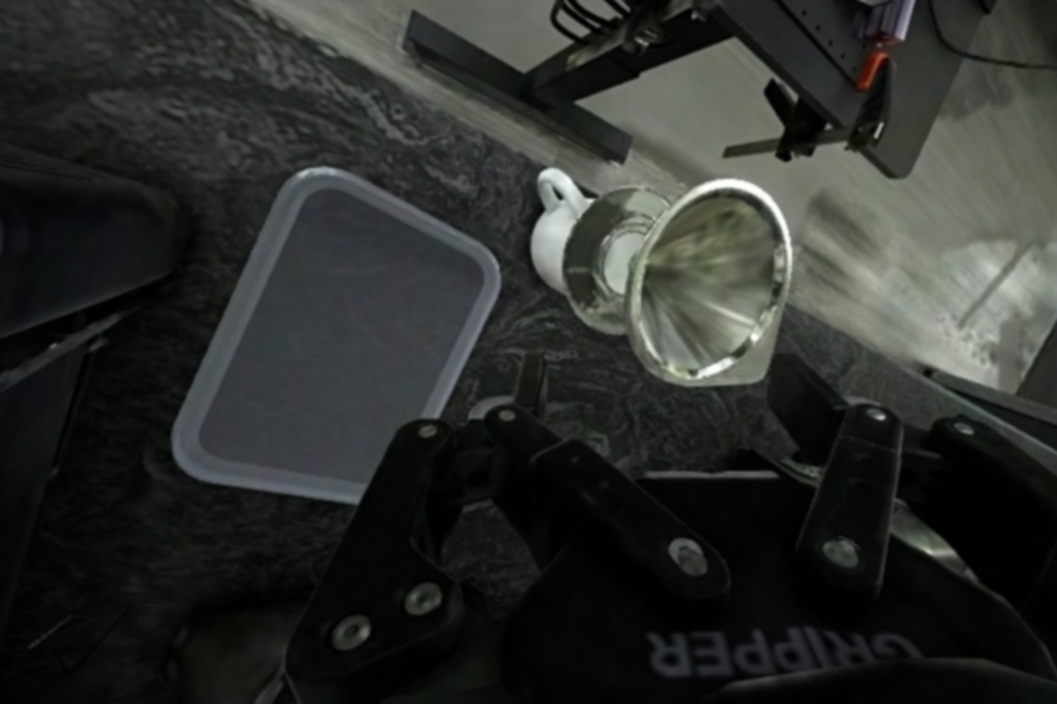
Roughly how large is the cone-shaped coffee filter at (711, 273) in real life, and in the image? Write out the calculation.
Real size ≈ 10.9 cm
Edge pixels: (685, 386), (734, 179)
Size in the image = √((734 − 685)² + (386 − 179)²) = 213 px
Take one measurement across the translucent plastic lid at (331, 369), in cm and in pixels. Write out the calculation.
Real size ≈ 22.0 cm
Edge pixels: (276, 492), (406, 203)
Size in the image = √((406 − 276)² + (492 − 203)²) = 317 px
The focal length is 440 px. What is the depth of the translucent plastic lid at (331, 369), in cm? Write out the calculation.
Distance from the camera = focal length × real size / size in the image = 440 × 22.0 / 317 = 30.5 cm
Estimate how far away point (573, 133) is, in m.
1.166
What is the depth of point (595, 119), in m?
1.181
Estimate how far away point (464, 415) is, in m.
0.373
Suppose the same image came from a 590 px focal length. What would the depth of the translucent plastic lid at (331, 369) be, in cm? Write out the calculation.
Distance from the camera = focal length × real size / size in the image = 590 × 22.0 / 317 = 40.9 cm
